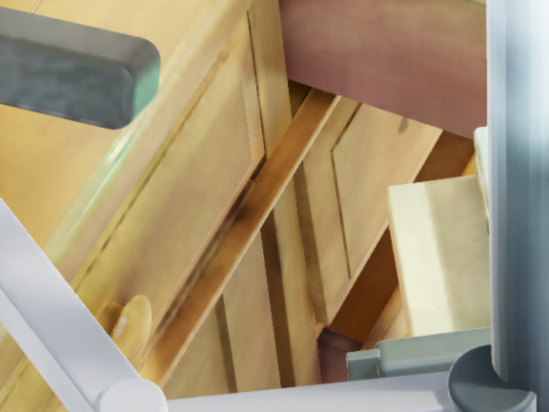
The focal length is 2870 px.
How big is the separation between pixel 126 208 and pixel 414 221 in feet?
0.55

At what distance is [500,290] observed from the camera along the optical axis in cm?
107.9

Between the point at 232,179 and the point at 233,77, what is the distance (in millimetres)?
78

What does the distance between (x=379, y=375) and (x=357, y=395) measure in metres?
0.24

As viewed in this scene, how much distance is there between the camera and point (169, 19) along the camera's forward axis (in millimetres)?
1466

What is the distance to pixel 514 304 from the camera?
108.0 cm

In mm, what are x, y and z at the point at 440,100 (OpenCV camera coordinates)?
(99, -63, 1717)

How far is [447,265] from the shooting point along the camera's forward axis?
58.35 inches

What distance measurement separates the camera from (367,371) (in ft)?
4.54

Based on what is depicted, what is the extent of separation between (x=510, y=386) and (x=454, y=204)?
0.39m

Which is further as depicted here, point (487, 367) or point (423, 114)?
point (423, 114)

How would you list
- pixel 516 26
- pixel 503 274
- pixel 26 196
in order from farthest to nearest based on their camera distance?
pixel 26 196, pixel 503 274, pixel 516 26

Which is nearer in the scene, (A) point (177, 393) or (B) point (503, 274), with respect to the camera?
(B) point (503, 274)

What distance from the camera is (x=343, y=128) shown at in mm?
1830

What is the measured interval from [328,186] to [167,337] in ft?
0.66

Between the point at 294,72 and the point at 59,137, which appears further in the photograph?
the point at 294,72

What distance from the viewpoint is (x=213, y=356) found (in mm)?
1806

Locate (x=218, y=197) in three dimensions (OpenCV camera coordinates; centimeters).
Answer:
(-3.3, -0.5, 168.4)

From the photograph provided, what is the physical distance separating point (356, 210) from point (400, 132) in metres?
0.07

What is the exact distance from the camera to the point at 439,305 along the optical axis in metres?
1.47

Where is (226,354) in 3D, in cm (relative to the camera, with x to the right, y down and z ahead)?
(-3.0, 9.4, 181.7)

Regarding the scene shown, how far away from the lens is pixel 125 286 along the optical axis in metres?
1.59

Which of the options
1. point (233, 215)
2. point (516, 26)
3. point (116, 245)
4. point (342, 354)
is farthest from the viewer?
point (342, 354)
